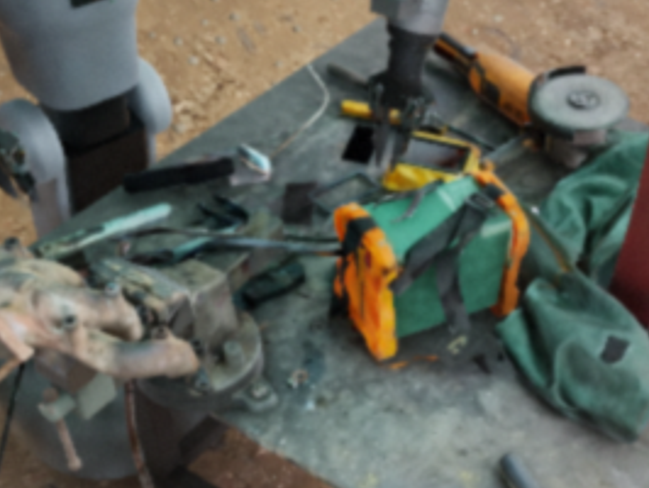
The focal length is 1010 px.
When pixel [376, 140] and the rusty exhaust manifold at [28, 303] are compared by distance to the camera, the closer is the rusty exhaust manifold at [28, 303].
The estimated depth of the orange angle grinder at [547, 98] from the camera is 1.8 m.
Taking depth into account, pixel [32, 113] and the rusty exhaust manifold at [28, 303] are 0.7 m apart.
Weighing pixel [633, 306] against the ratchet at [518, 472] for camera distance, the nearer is the ratchet at [518, 472].
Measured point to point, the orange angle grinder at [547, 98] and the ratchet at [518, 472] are 0.8 m apart.
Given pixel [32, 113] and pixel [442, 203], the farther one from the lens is pixel [32, 113].
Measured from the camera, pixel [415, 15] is 1.3 m away.
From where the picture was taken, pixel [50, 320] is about 1.2 m away.
